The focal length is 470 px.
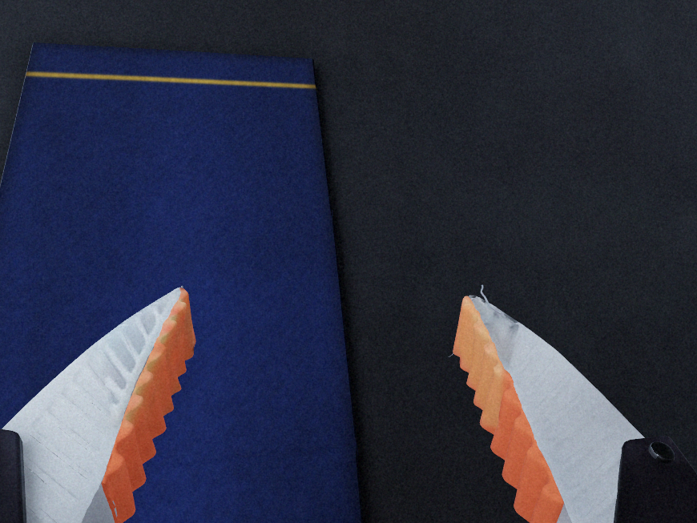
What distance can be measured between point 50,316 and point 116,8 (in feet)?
0.461

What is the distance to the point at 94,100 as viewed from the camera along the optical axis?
180 mm

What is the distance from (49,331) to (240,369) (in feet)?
0.202

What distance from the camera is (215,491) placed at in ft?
0.471

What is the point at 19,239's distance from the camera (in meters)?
0.156

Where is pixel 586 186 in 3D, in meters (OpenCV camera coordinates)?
(0.113, -0.036, 0.227)

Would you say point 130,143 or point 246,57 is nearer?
point 130,143

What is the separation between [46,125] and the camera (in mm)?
172

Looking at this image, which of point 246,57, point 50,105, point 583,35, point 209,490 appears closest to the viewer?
point 209,490

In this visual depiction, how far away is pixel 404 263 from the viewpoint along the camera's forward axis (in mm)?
191

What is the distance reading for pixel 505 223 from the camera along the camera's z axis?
0.687 ft

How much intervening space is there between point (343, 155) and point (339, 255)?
0.046 m

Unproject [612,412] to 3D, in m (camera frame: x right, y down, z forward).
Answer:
(0.040, 0.023, 0.073)

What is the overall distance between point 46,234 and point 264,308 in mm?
79

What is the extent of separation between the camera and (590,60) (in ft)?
0.855

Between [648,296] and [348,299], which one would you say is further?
[648,296]

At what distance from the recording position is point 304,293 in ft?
0.564

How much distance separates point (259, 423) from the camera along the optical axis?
6.03 inches

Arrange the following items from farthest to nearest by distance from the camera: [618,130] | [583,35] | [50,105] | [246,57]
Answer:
[583,35], [618,130], [246,57], [50,105]

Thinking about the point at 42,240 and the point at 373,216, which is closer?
the point at 42,240

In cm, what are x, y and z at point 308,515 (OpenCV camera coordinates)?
(-1.2, 7.8, 14.7)

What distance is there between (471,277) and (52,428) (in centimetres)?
15.9

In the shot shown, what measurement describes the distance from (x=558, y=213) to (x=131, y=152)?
0.602ft
